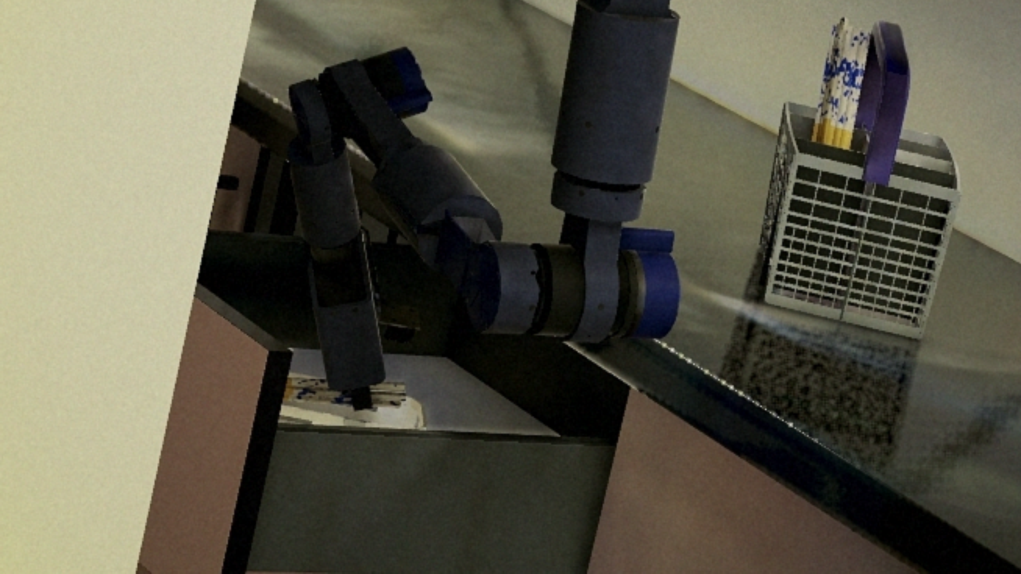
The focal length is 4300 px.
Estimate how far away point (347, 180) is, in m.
3.347
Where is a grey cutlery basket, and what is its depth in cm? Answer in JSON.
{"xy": [815, 233], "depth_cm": 345.2}
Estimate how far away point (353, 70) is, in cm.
330.9
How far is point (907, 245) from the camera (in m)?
3.448
